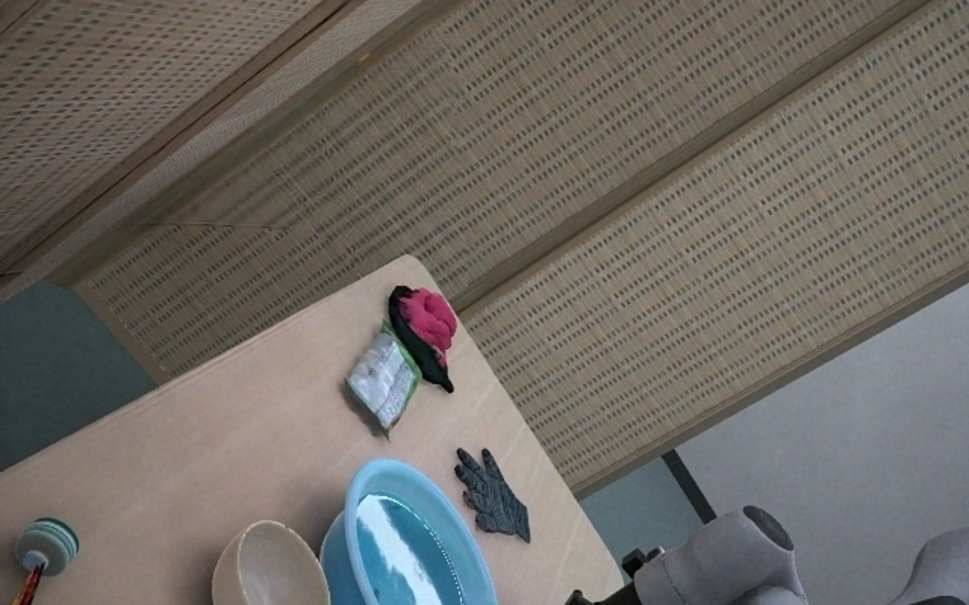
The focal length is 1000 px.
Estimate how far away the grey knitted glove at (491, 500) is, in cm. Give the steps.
Real size ~ 14.7 cm
Endpoints: (458, 449), (513, 533)
Size in pixels = sqrt((513 - 458)**2 + (533 - 449)**2) = 100 px
Depth = focal length * real size / size in pixels = 1000 * 14.7 / 100 = 147.0 cm
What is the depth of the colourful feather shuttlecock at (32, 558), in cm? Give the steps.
Real size ~ 3.5 cm
Endpoints: (16, 542), (51, 576)
Size in pixels = sqrt((51 - 16)**2 + (576 - 542)**2) = 49 px
Depth = focal length * real size / size in pixels = 1000 * 3.5 / 49 = 71.4 cm
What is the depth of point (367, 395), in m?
1.27
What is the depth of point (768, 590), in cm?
115.5
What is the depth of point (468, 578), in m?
1.15
